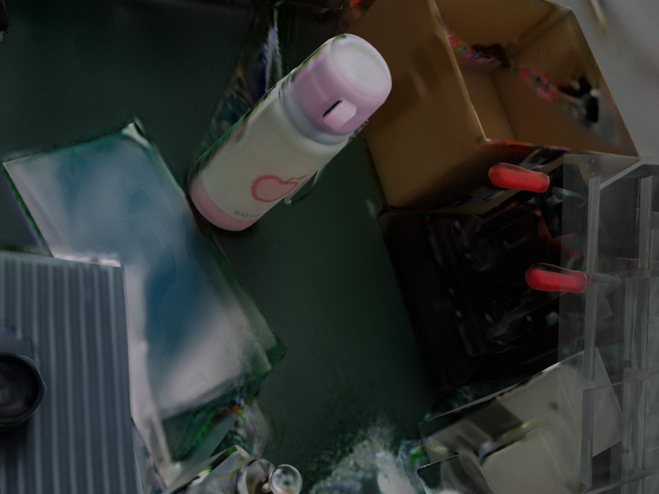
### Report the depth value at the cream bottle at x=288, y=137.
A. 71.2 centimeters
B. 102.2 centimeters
A. 71.2 centimeters

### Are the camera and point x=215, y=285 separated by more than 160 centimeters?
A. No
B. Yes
A. No

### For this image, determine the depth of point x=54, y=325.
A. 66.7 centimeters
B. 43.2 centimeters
A. 66.7 centimeters

